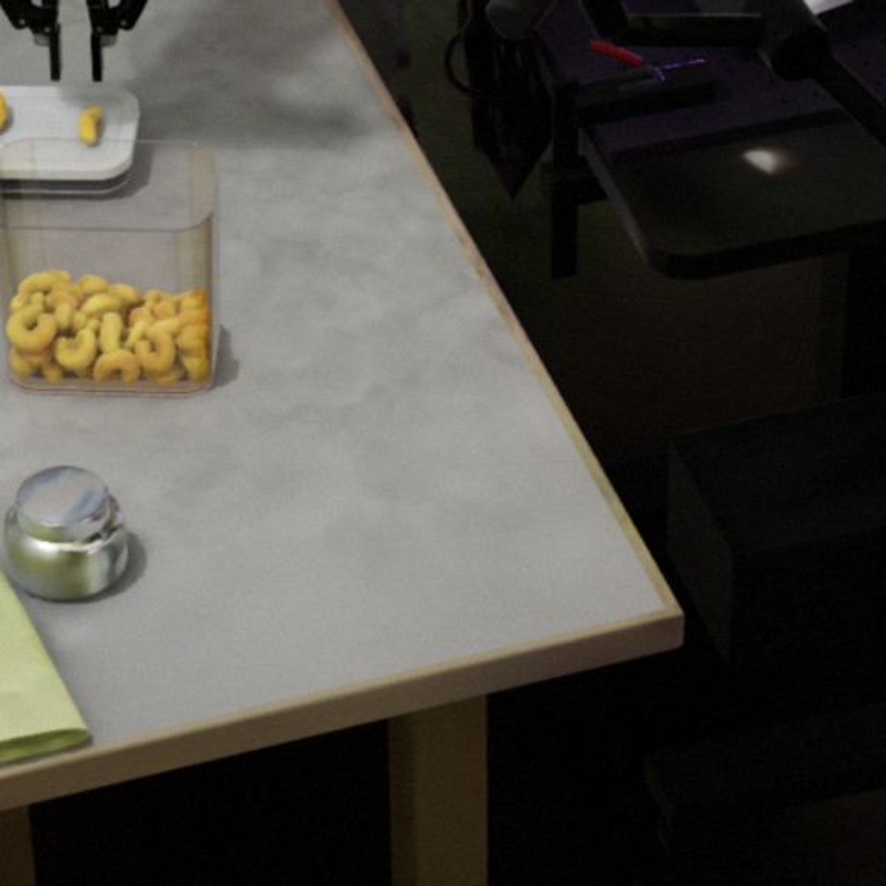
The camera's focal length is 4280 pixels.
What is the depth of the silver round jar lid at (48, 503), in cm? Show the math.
Physical size ≈ 6.0 cm
Edges: (17, 507), (107, 497)
Apparent size = √((107 − 17)² + (507 − 497)²) = 91 px
Distance = focal length × physical size / apparent size = 4280 × 6.0 / 91 = 282.2 cm
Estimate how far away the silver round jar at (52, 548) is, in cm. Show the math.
Physical size ≈ 8.0 cm
Edges: (6, 553), (125, 542)
Apparent size = √((125 − 6)² + (553 − 542)²) = 120 px
Distance = focal length × physical size / apparent size = 4280 × 8.0 / 120 = 285.3 cm
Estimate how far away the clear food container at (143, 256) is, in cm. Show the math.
Physical size ≈ 18.0 cm
Edges: (101, 138), (101, 395)
Apparent size = 395 − 138 = 257 px
Distance = focal length × physical size / apparent size = 4280 × 18.0 / 257 = 299.8 cm
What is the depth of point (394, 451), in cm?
295.5
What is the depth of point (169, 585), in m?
2.856
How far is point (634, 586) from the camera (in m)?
2.841
